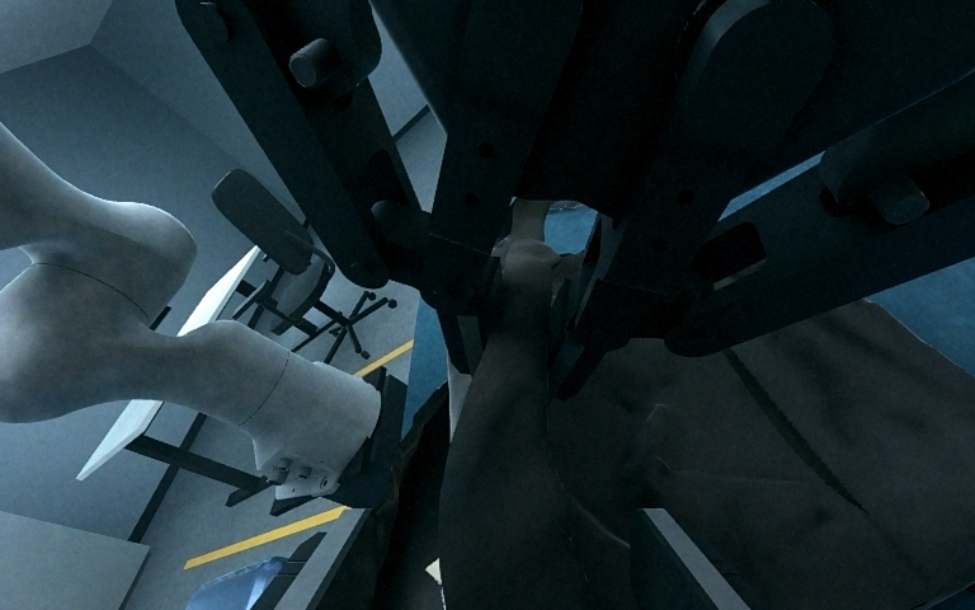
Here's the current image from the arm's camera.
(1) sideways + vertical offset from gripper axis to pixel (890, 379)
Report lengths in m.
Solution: The gripper should go 0.215m right and 0.016m up.
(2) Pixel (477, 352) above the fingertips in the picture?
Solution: Yes.
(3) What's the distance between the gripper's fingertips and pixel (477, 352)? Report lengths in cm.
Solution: Close to 4.8cm.
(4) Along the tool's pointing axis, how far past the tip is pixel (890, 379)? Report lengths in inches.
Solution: 5.0in along the approach axis.
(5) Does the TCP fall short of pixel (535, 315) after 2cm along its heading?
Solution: No.
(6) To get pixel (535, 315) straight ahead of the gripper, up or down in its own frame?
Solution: The gripper should go up.
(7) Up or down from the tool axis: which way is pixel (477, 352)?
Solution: You'd move up.
